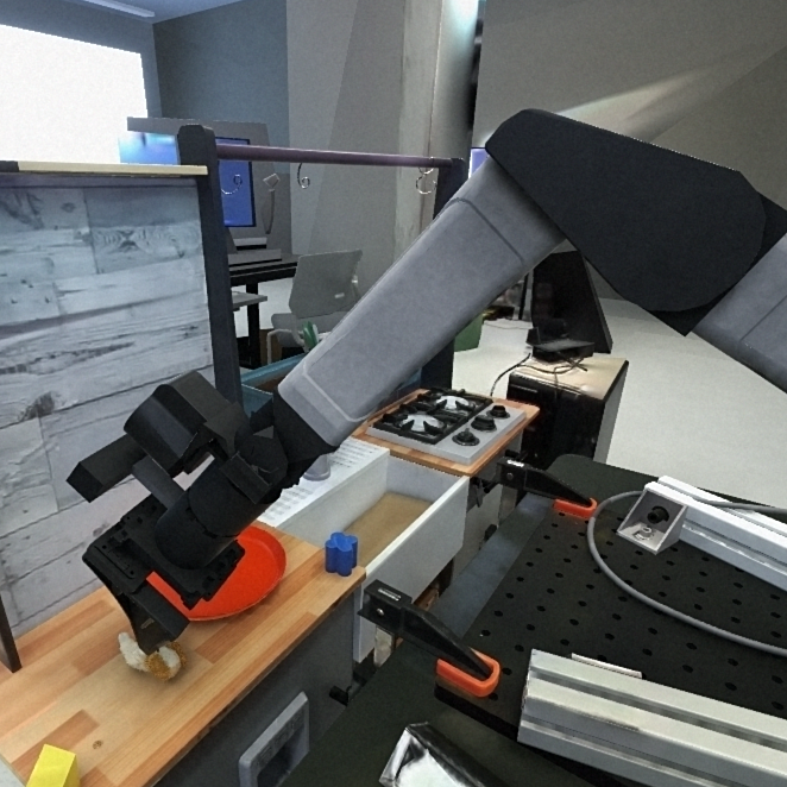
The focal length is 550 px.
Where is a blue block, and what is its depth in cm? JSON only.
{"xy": [345, 558], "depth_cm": 67.9}
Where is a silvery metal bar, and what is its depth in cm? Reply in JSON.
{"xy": [433, 770], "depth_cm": 30.7}
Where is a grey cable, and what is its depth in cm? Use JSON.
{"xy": [685, 617], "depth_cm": 41.7}
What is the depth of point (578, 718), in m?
0.30
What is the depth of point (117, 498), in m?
0.66
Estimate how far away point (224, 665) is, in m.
0.56
